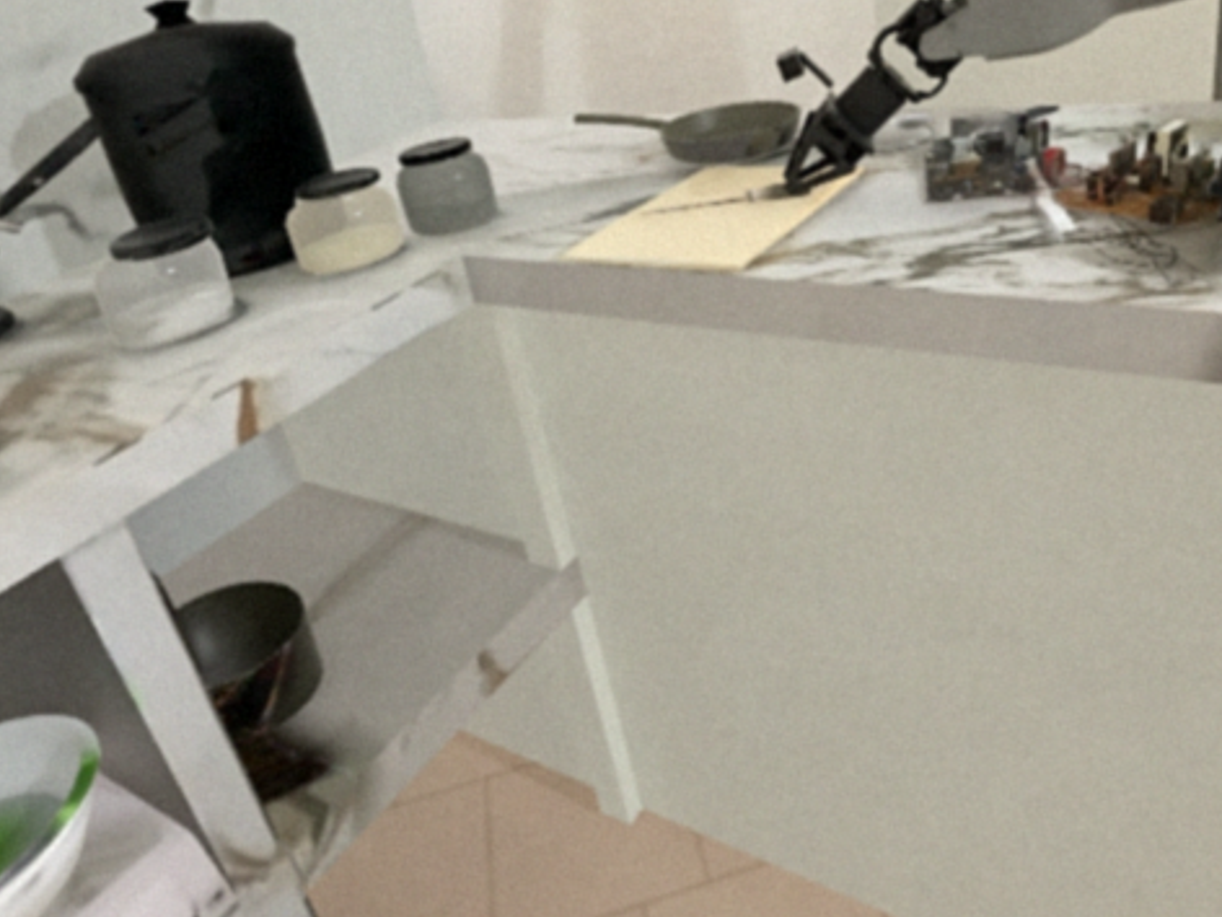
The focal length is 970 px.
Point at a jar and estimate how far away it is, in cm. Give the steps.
Pixel: (446, 169)
Opposite edges: (434, 143), (456, 232)
Size in pixels = sqrt((456 - 434)**2 + (232 - 143)**2) = 92 px
True size ~ 11.5 cm
Distance from the camera = focal length * true size / size in pixels = 970 * 11.5 / 92 = 121.2 cm
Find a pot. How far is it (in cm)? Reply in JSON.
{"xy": [234, 656], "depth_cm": 128.2}
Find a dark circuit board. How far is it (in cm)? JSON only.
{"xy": [1000, 141], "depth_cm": 111.9}
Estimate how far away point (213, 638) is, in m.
1.28
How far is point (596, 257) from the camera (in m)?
1.03
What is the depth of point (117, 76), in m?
1.06
